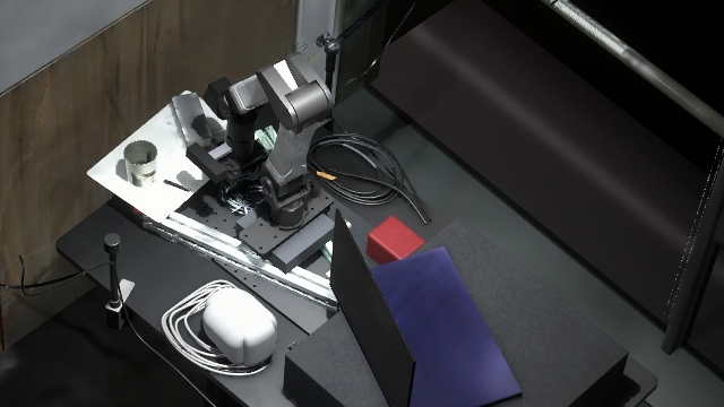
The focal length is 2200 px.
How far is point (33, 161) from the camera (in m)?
4.795
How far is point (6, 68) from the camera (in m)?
4.496
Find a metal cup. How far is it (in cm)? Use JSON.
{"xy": [140, 158], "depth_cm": 436.8}
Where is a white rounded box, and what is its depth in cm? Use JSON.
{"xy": [241, 313], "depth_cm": 411.2}
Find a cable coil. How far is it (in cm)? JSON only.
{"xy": [309, 166], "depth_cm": 446.8}
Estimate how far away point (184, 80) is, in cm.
506.3
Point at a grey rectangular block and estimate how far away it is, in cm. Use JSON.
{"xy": [189, 123], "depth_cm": 442.4}
